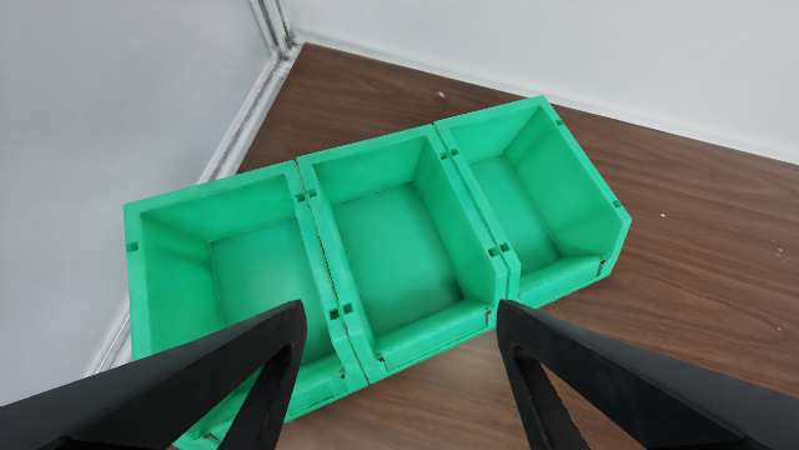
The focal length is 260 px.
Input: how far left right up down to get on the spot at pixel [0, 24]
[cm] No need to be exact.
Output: 24 left, 12 up
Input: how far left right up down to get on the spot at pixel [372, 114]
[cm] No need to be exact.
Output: 4 left, 8 up
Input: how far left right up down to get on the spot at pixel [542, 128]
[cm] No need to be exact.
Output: 14 right, 6 up
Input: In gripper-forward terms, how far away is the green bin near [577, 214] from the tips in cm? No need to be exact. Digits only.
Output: 17
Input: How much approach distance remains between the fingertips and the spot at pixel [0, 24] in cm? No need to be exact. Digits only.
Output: 12
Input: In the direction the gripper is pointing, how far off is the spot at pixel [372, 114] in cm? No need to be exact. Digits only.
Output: 28
